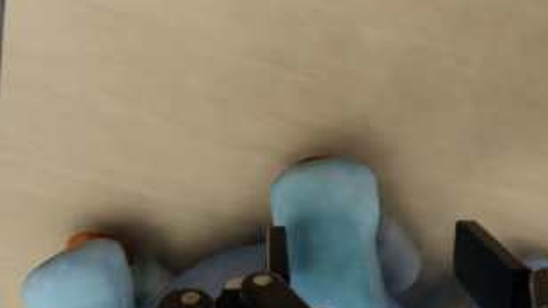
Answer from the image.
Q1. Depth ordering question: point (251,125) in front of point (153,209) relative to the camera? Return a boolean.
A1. True

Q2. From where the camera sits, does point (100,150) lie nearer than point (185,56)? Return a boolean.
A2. False

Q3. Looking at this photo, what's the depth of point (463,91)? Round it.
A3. Roughly 0.17 m

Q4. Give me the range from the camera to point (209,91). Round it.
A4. Roughly 0.17 m

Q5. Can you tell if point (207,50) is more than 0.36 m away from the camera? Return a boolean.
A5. False

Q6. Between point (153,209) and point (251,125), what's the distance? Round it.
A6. Roughly 0.07 m

